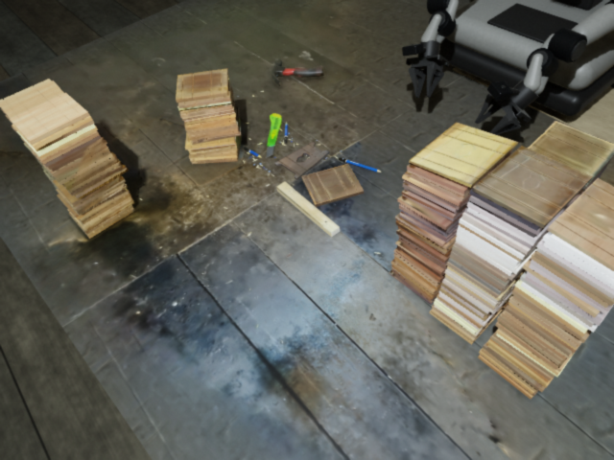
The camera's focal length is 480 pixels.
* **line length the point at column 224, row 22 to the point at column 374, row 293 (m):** 1.42
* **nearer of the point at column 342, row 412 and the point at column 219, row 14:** point at column 342, row 412
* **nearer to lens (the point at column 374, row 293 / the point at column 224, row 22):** point at column 374, row 293
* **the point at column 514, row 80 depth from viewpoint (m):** 1.40
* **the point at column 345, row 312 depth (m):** 1.05
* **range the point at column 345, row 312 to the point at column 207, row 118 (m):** 0.65
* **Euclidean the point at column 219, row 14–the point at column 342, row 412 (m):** 1.72
